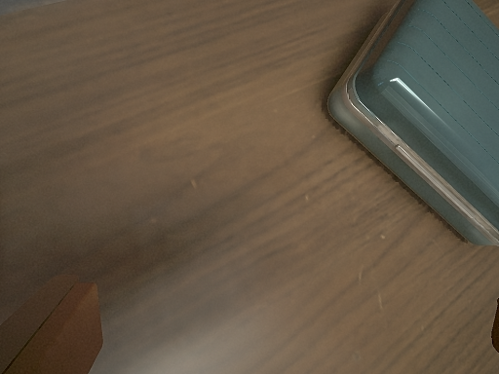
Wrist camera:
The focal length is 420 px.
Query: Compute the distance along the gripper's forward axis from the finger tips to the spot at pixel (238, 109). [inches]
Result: The spot at pixel (238, 109) is 5 in ahead.
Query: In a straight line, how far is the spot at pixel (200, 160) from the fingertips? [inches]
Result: Around 4 in to the spot at pixel (200, 160).
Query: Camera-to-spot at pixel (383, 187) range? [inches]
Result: It's about 8 in away.
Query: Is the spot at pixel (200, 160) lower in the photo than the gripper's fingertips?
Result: No.
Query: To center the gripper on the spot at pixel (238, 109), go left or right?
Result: Left, judging by the image.
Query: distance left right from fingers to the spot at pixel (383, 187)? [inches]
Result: 2 in right, more or less.
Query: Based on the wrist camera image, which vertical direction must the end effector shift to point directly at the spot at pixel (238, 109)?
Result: Move the hand up.
